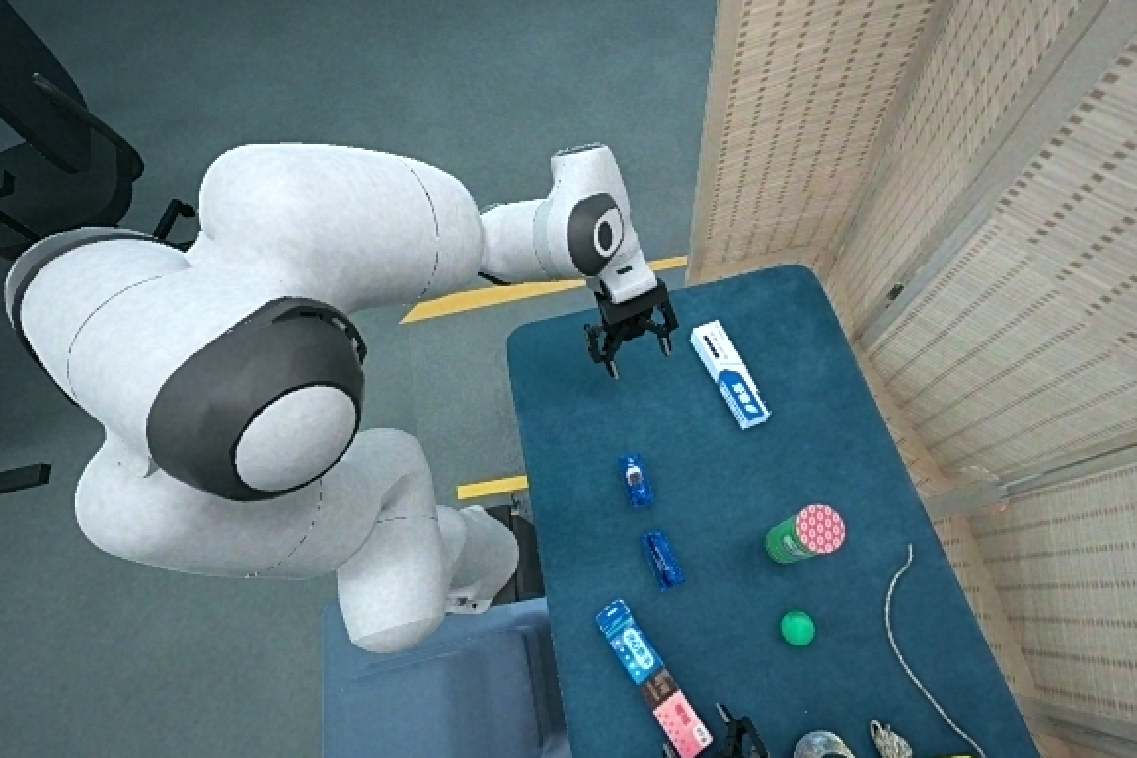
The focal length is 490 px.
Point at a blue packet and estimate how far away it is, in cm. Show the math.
Pixel: (644, 490)
Opposite edges: (627, 456), (643, 505)
Size in the image = sqrt((643 - 627)**2 + (505 - 456)**2) = 52 px
Real size ~ 9.4 cm
Depth = focal length * real size / size in the image = 490 * 9.4 / 52 = 88.6 cm
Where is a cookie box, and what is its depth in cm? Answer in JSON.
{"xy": [610, 620], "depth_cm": 81.2}
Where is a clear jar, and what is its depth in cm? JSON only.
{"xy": [828, 743], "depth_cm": 72.2}
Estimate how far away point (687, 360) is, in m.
1.03
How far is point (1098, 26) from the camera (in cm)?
51.7
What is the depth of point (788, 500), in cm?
92.0
